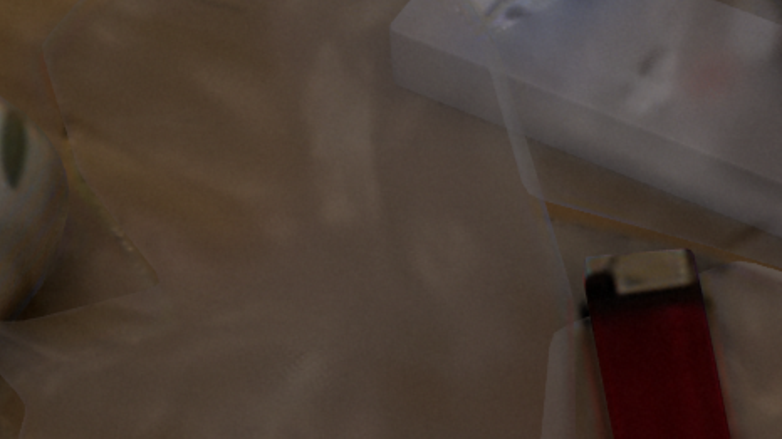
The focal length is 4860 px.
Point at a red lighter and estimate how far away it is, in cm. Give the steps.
Location: (673, 396)
Endpoints: (599, 359), (711, 337)
Size in the image = √((711 - 599)² + (359 - 337)²) = 114 px
Physical size ≈ 2.1 cm
Depth = focal length × physical size / size in the image = 4860 × 2.1 / 114 = 89.5 cm
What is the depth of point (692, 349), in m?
0.901
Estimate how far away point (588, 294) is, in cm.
91.5
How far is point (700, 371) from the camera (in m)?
0.898
